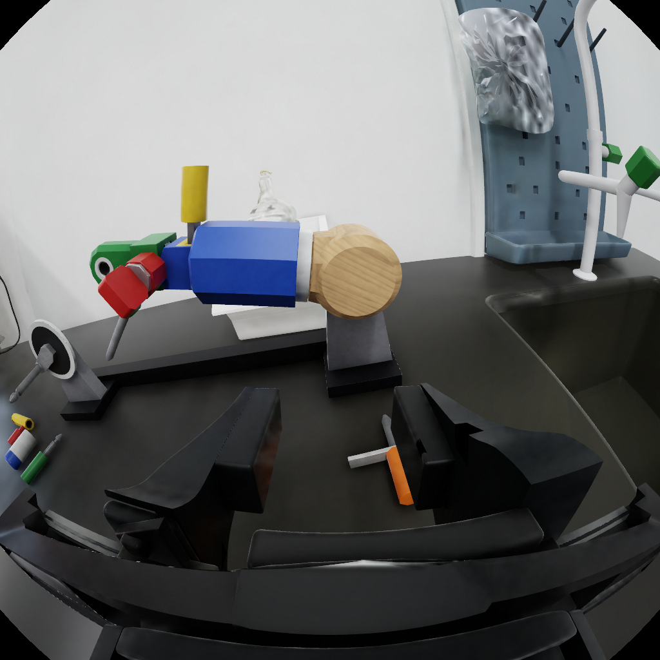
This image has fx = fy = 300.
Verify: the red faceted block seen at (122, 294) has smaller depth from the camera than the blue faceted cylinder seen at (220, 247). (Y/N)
Y
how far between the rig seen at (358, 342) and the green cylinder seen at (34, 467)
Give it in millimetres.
407 mm
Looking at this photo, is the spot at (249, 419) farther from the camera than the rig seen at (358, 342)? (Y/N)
N
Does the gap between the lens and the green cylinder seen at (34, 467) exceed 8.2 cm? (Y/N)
Y
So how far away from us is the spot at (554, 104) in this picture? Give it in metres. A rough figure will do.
0.35 m
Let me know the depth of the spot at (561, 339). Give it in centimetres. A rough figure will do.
44 cm
